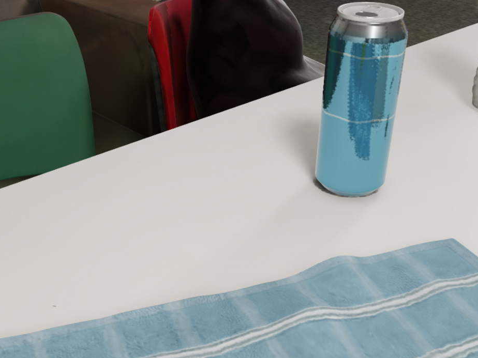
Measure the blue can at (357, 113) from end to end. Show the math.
Physical size ~ 17.1 cm
Edges: (347, 195), (372, 2)
Apparent size = sqrt((372 - 347)**2 + (195 - 2)**2) = 195 px
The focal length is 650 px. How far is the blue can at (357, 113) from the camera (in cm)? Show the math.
Depth = focal length * physical size / apparent size = 650 * 17.1 / 195 = 57.0 cm
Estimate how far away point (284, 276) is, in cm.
51.0
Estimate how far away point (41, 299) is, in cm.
48.8
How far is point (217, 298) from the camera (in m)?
0.482
